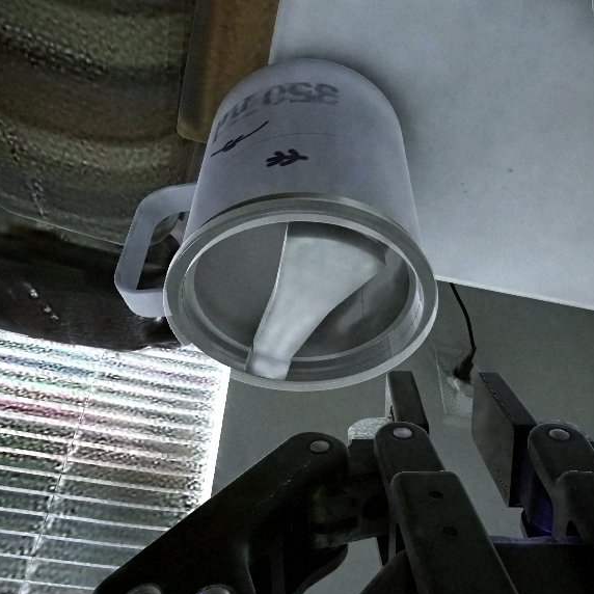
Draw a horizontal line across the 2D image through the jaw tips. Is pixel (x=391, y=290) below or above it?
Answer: above
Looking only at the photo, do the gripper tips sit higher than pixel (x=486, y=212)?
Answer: no
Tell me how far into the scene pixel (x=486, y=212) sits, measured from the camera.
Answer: 28.7 centimeters
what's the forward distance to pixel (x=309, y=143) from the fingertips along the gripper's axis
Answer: 3.3 centimeters
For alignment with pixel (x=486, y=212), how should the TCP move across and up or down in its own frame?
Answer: right by 4.5 centimeters; up by 4.2 centimeters
